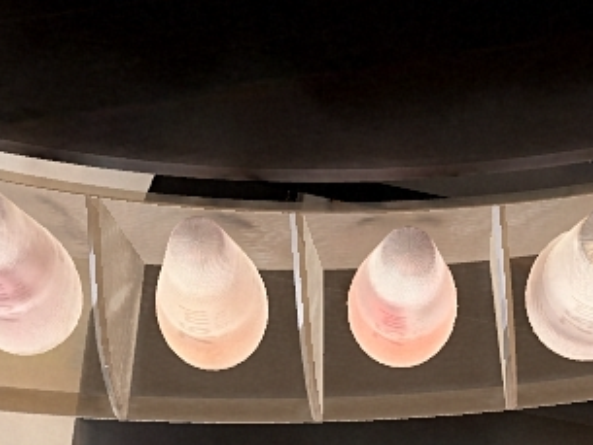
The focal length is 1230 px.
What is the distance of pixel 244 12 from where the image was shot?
0.773ft

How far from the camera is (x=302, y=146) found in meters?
0.213

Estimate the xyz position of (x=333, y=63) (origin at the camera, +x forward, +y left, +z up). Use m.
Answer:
(0.226, -0.007, 0.029)

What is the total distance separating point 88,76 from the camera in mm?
223

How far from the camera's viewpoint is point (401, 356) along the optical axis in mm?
244

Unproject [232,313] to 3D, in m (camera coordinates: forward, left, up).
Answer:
(0.221, 0.011, -0.016)

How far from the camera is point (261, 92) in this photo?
22.2 cm

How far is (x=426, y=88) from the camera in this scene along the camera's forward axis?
0.219 meters

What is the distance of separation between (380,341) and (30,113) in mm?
76

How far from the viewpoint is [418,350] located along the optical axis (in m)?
0.240

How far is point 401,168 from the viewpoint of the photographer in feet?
0.683
